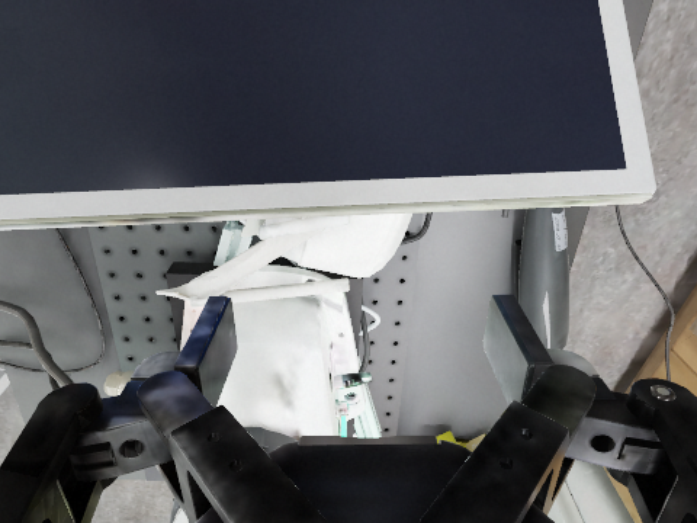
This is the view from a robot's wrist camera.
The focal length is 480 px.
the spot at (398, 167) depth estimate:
0.132 metres
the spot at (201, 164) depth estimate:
0.133 metres
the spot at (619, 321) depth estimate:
1.440 metres
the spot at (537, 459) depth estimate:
0.089 metres
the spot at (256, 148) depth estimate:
0.134 metres
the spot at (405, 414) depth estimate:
0.570 metres
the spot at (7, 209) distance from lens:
0.131 metres
